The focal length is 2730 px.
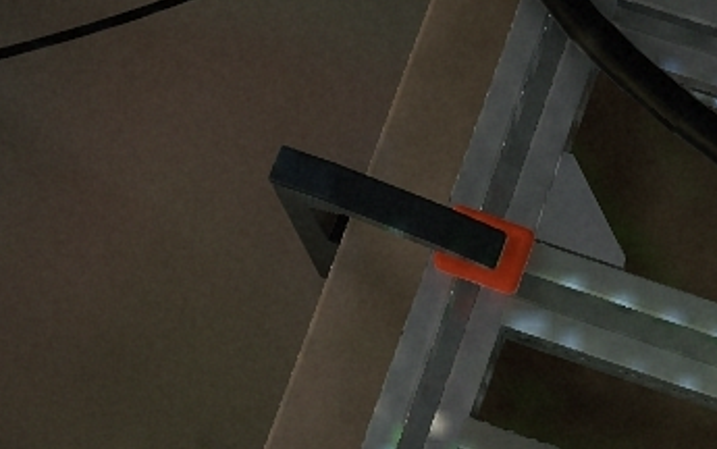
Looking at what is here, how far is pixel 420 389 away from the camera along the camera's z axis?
112.5 cm

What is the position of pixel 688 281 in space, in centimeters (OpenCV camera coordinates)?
(13.8, 2.4, 115.1)

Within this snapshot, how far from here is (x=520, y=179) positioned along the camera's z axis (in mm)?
1127

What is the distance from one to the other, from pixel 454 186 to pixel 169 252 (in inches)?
34.72

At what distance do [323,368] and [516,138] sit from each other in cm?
12.7

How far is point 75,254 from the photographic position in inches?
78.76

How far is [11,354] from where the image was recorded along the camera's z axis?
1.991 metres

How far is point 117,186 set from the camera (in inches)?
79.04

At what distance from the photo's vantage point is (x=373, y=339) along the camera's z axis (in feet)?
3.800

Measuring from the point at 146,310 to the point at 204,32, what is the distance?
0.213 metres

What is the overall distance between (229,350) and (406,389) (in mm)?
868

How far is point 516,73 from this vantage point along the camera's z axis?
1135mm

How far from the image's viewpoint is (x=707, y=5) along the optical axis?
1133 millimetres

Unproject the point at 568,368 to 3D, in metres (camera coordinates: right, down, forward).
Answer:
(0.088, 0.060, 1.149)

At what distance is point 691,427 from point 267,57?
923mm

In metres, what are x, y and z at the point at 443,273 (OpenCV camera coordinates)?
(0.035, 0.020, 1.122)

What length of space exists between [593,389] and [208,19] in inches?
36.63

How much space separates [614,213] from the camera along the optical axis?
1159 millimetres
